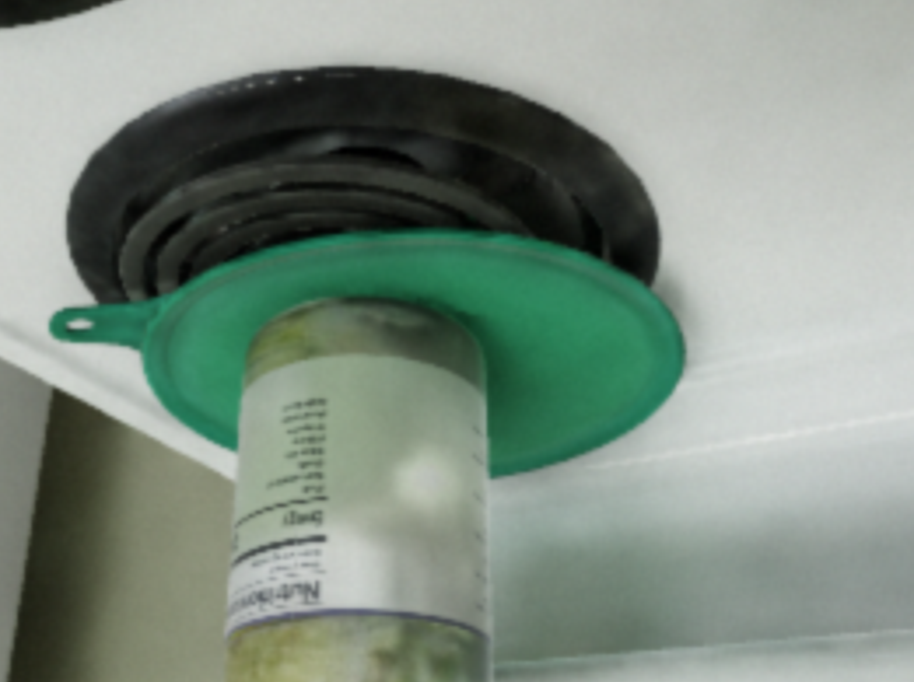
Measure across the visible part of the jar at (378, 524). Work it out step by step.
True size ≈ 8.0 cm
Opposite edges: (231, 524), (489, 524)
Size in the image = 489 − 231 = 258 px
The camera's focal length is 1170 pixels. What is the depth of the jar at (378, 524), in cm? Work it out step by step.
Depth = focal length × true size / size in the image = 1170 × 8.0 / 258 = 36.3 cm
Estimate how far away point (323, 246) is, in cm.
34.8
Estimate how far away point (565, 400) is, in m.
0.45
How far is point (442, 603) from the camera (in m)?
0.34
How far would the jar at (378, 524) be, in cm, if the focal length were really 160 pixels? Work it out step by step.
Depth = focal length × true size / size in the image = 160 × 8.0 / 258 = 5.0 cm
